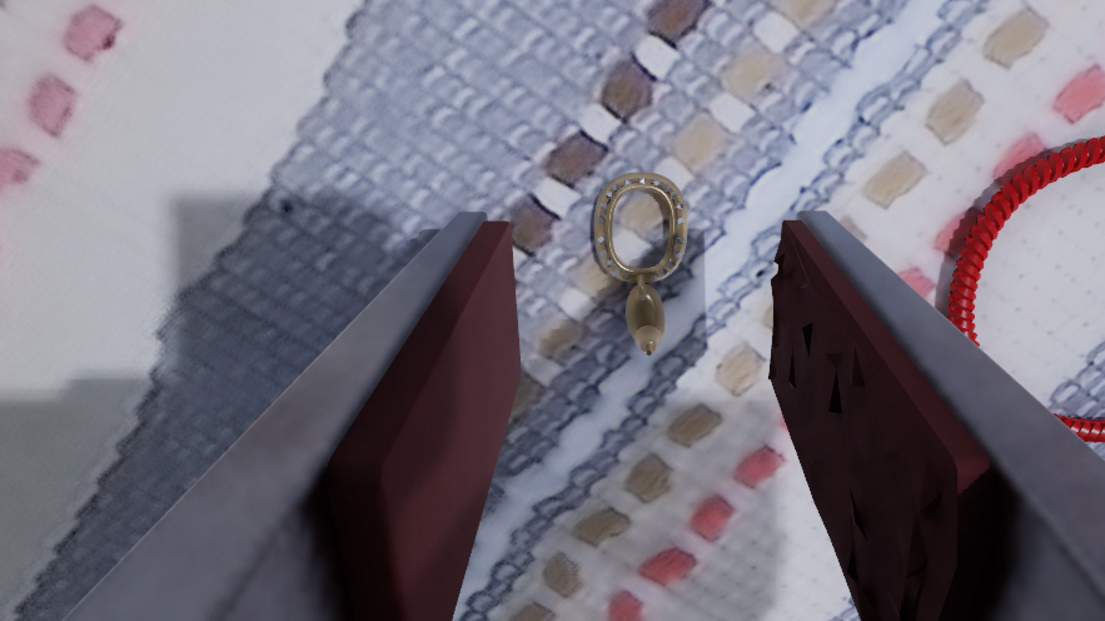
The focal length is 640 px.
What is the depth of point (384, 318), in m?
0.050
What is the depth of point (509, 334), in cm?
7.4
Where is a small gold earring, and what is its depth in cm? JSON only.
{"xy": [647, 333], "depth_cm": 9.9}
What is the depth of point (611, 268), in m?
0.101
